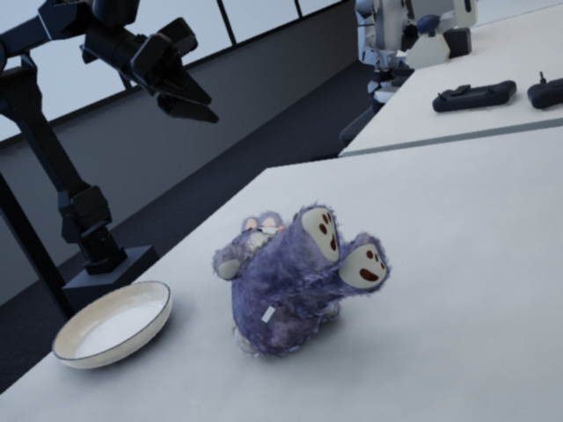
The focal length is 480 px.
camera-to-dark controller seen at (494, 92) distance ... 105.9 centimeters.
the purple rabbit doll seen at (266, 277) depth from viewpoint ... 50.6 centimeters.
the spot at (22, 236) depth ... 156.7 centimeters.
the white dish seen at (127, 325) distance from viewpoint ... 73.2 centimeters.
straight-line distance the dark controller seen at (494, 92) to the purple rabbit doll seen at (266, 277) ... 80.5 centimeters.
